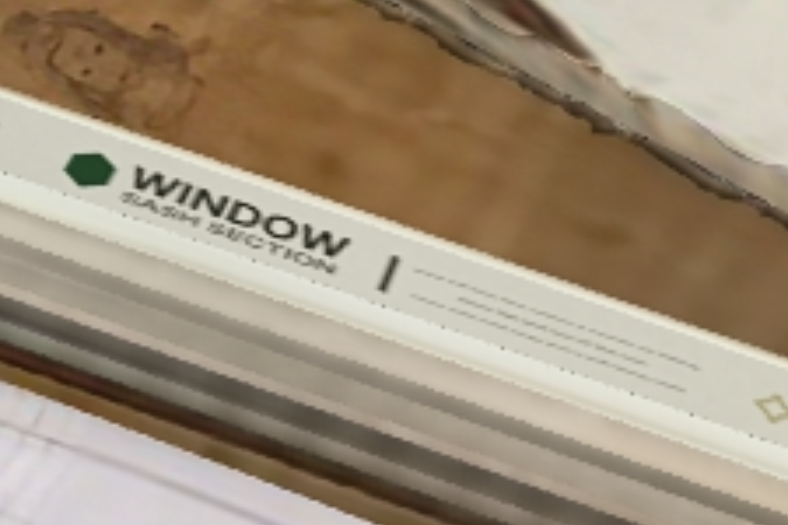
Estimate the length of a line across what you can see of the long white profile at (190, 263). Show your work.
True size ≈ 7.4 cm
Opposite edges: (144, 391), (226, 164)
Apparent size = √((226 - 144)² + (391 - 164)²) = 241 px
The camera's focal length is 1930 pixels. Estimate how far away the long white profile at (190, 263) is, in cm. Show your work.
Distance = focal length × true size / apparent size = 1930 × 7.4 / 241 = 59.3 cm
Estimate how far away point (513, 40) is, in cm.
71.0
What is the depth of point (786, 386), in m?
0.568
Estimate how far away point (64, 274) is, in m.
0.601
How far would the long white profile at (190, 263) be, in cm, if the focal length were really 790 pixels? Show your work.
Distance = focal length × true size / apparent size = 790 × 7.4 / 241 = 24.3 cm
